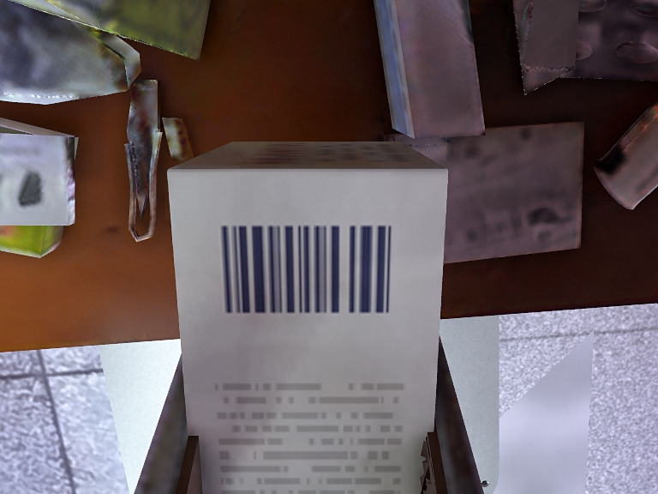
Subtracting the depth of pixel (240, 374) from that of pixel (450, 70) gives 0.056 m.
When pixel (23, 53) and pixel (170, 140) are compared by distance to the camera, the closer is pixel (23, 53).
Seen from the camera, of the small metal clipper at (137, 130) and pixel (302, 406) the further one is the small metal clipper at (137, 130).
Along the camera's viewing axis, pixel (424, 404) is 0.104 m out.
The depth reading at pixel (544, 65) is 0.209 m.
